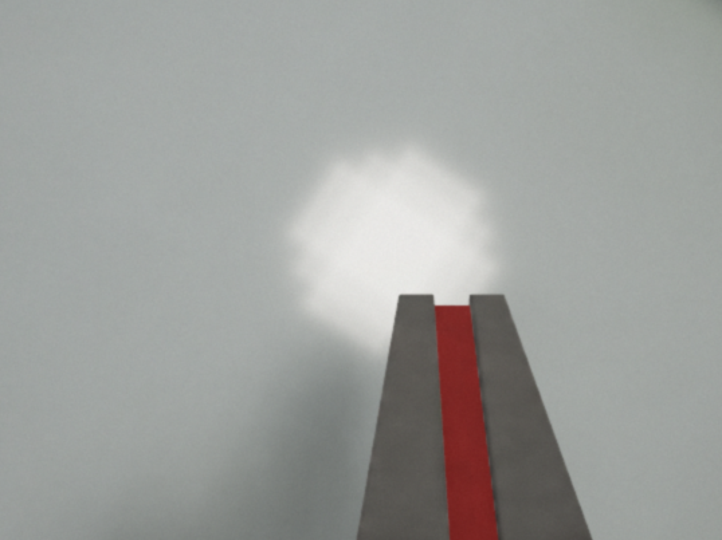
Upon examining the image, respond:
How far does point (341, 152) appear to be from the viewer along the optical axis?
0.913 feet

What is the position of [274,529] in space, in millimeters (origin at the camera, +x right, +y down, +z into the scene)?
(-20, 60, 274)

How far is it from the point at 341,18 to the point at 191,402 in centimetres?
9.6

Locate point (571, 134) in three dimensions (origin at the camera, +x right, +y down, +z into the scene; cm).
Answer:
(5.0, -3.2, 28.2)

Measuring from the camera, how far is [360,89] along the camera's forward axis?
27.9 cm

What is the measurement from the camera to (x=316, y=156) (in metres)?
0.278

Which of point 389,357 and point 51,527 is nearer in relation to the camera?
point 389,357

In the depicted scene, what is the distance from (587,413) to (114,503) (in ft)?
0.364

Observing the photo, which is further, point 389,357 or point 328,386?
point 328,386

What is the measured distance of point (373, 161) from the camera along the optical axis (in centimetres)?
27.9

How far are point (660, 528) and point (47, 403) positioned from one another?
0.145 m

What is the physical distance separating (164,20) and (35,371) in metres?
0.086

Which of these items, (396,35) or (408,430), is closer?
(408,430)

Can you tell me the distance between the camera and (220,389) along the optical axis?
27.5cm

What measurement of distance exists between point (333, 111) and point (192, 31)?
0.038m

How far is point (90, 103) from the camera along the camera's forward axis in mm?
276

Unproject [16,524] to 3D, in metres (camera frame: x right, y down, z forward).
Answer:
(-0.077, 0.057, 0.271)

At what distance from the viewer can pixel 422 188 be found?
0.279 metres

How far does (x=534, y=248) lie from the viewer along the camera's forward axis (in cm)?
28.0

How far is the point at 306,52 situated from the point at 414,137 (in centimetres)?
3.2

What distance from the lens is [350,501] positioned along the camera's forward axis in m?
0.275
